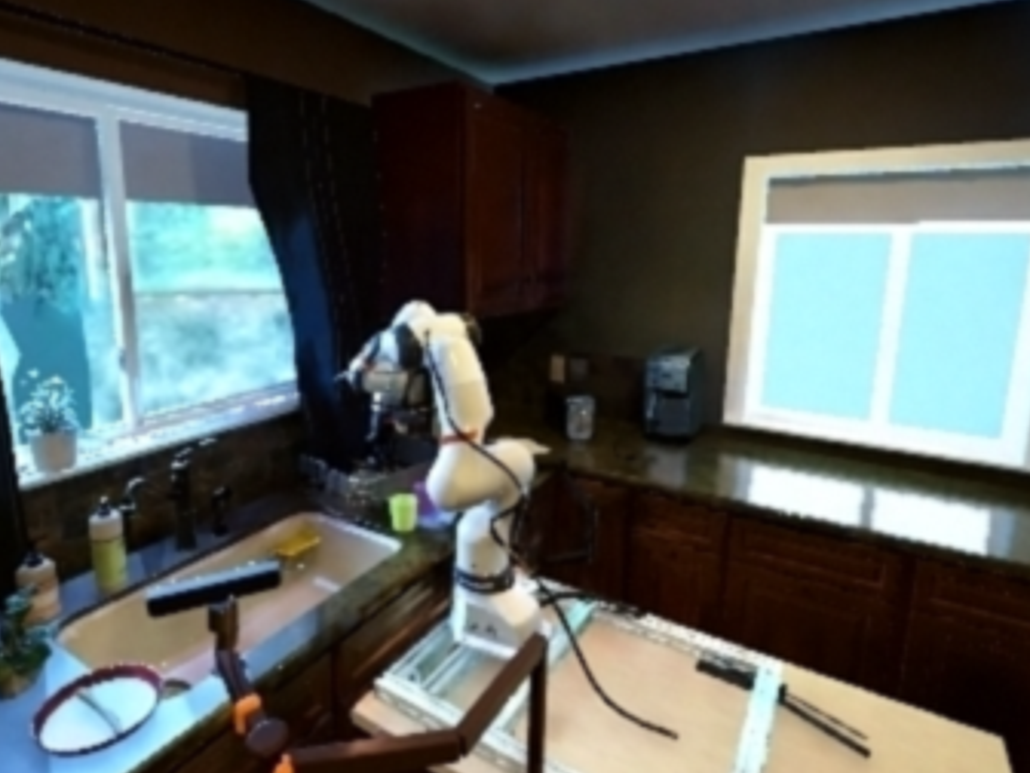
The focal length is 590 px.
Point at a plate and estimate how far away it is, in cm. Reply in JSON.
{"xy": [133, 707], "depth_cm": 101.4}
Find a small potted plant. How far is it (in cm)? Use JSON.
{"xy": [7, 670], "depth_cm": 98.4}
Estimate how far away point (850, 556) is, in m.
1.719
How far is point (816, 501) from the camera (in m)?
1.853
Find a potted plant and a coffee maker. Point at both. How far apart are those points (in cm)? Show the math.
Potted plant: at (47, 446), depth ≈ 130.9 cm
Coffee maker: at (685, 372), depth ≈ 229.2 cm
Gap across the image ≈ 177.9 cm
Depth gap = 229.2 − 130.9 = 98.3 cm
Total distance = √(gap across the image² + depth gap²) = √(177.9² + 98.3²) = 203.3 cm
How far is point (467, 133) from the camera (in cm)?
193.2
